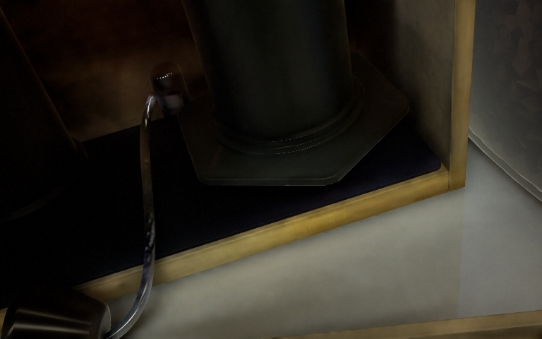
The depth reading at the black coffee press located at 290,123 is 9 inches.
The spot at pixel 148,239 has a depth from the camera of 9 inches.
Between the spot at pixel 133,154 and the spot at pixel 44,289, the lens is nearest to the spot at pixel 44,289.
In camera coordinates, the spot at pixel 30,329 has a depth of 7 inches.
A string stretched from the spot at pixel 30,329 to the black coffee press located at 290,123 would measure 5 inches.
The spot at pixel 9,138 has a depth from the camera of 8 inches.
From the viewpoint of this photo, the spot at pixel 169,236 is 9 inches away.
